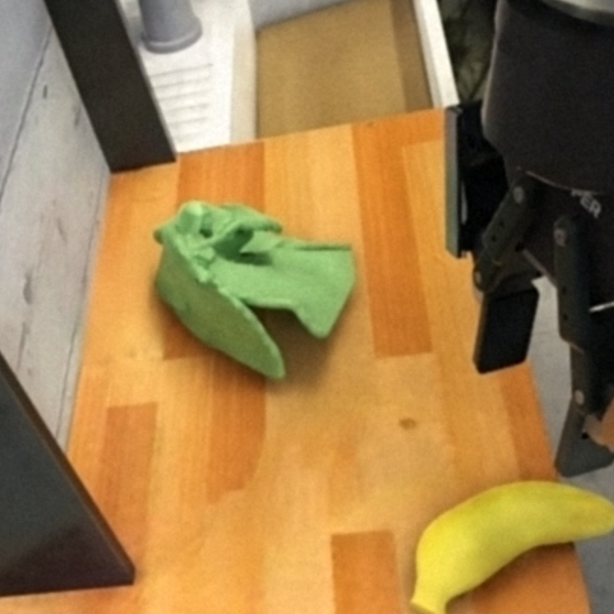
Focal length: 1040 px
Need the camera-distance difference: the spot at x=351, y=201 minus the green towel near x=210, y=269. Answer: The spot at x=351, y=201 is farther from the camera than the green towel near x=210, y=269 by 12.6 cm.
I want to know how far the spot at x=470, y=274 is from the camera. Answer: Relative to the camera, the spot at x=470, y=274 sits at a depth of 59.7 cm.
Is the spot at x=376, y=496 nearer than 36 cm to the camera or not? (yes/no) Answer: no
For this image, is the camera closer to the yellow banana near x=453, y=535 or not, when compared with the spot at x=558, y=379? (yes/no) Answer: yes
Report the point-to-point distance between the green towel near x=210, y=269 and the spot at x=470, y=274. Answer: Straight-line distance, the green towel near x=210, y=269 to the spot at x=470, y=274: 15.3 cm.
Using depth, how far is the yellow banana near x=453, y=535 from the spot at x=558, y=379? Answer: A string stretched from the yellow banana near x=453, y=535 to the spot at x=558, y=379 would measure 86.5 cm.
